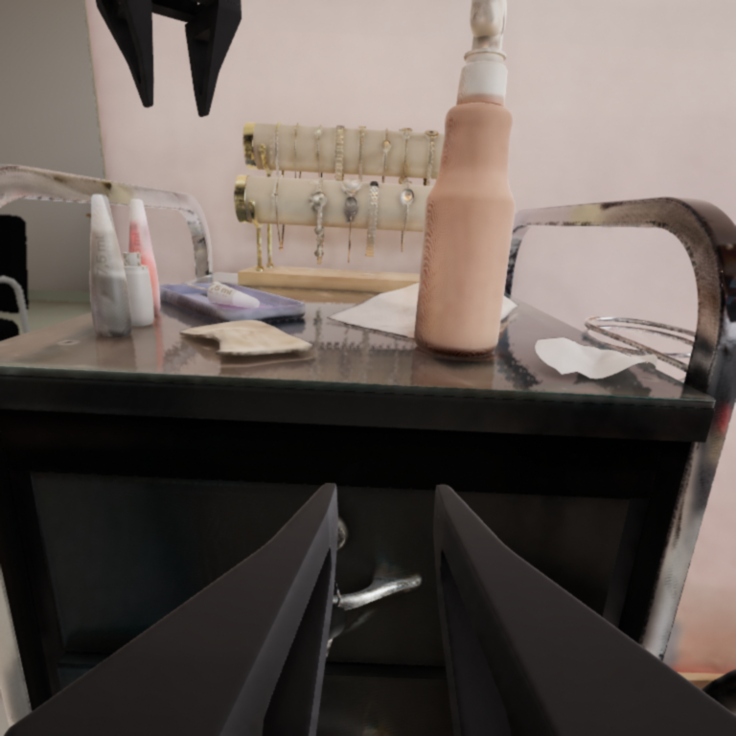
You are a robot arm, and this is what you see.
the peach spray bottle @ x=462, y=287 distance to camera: 11.4 in
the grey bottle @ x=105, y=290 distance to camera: 11.7 in
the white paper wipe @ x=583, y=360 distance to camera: 11.1 in
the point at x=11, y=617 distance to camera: 12.1 in
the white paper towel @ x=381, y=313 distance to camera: 16.0 in
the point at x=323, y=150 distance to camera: 22.7 in
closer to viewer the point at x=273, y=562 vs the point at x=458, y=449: the point at x=273, y=562
